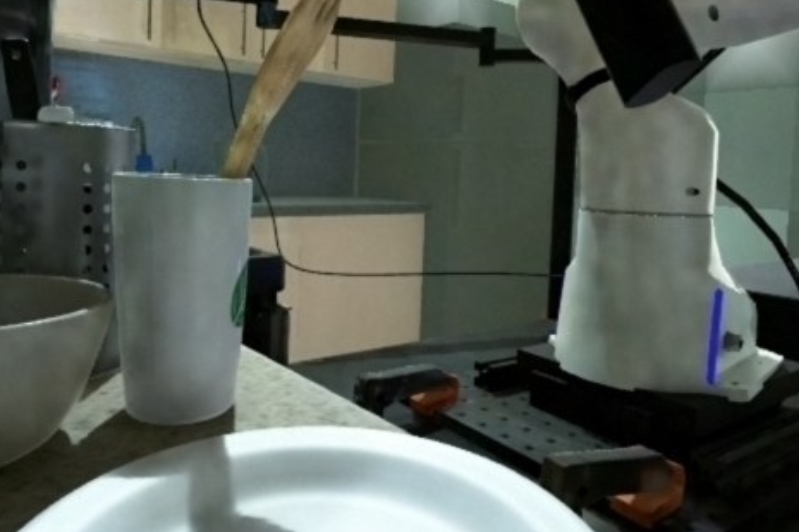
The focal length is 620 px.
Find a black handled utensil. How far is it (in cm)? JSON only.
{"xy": [26, 76], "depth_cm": 43.4}
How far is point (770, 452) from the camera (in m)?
0.446
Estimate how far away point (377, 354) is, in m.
0.752
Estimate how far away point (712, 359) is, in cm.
48.4
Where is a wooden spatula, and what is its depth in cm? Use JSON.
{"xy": [299, 24], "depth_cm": 35.2}
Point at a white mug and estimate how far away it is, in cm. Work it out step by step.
Position in the image: (176, 249)
Opposite edges: (182, 175), (182, 423)
Span in the image = 423 - 175 = 248 px
Actual span ≈ 14.9 cm
Depth = focal length * actual span / span in the image = 620 * 14.9 / 248 = 37.2 cm
